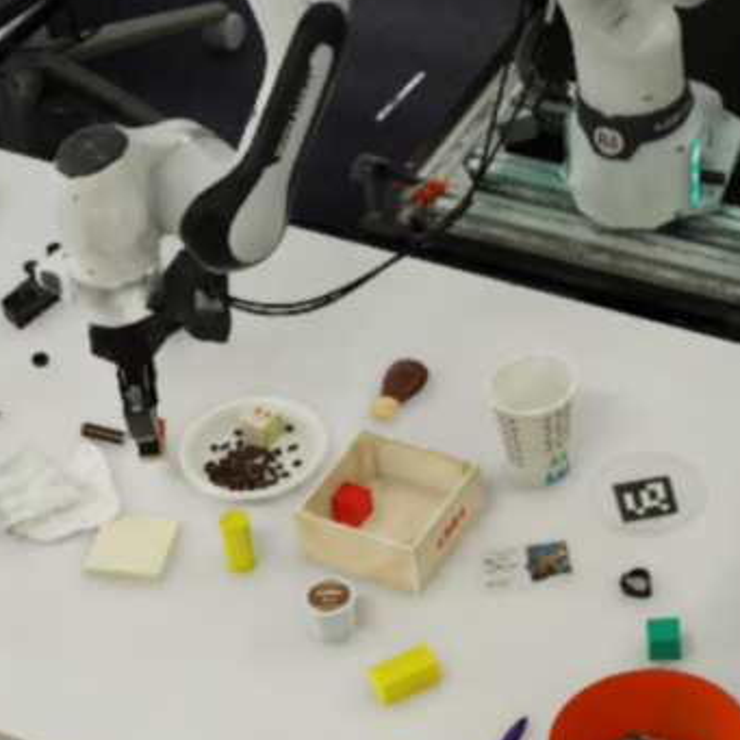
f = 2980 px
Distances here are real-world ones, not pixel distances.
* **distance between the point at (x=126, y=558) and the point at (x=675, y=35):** 0.79 m
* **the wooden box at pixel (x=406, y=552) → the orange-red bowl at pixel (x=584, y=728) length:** 0.27 m
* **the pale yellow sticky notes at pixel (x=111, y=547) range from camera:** 2.91 m
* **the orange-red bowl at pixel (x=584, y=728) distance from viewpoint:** 2.63 m
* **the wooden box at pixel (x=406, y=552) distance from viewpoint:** 2.80 m
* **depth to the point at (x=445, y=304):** 3.15 m
